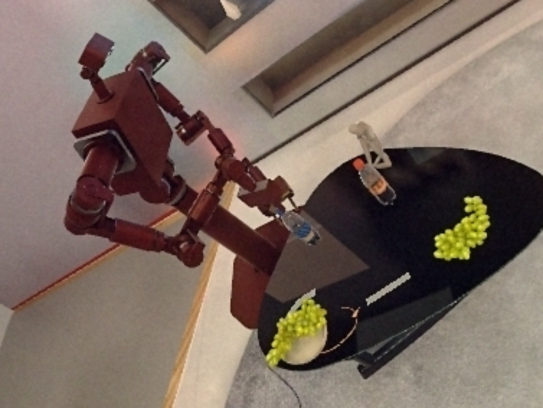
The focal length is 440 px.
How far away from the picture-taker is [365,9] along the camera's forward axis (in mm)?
2439

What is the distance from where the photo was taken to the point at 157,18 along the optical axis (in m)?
2.19

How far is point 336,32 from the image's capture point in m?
2.56

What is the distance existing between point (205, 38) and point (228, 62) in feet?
0.72

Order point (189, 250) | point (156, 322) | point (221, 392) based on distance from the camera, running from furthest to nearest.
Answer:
point (156, 322) → point (221, 392) → point (189, 250)

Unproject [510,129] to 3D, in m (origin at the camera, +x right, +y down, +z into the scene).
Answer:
(1.082, -0.313, 1.740)

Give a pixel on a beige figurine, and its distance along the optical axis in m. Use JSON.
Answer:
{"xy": [360, 130], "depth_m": 1.520}

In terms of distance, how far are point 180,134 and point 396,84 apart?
1.39 metres

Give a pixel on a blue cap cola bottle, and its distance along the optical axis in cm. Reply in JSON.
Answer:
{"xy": [301, 229], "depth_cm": 157.4}

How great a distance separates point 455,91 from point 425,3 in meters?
0.60

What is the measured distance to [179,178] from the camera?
1.58m

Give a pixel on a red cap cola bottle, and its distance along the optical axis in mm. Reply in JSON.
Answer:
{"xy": [368, 179], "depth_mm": 1414}

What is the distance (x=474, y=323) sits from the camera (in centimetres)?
143.6

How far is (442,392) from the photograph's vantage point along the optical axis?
1.37 meters

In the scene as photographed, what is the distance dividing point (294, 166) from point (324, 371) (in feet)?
4.40

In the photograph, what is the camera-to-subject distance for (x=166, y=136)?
1.50 m

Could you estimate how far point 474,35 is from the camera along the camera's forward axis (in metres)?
2.19

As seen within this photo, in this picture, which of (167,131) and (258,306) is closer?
(167,131)

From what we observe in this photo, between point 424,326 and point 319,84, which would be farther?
point 319,84

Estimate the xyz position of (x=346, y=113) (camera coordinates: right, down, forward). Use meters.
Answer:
(0.470, -0.558, 2.637)
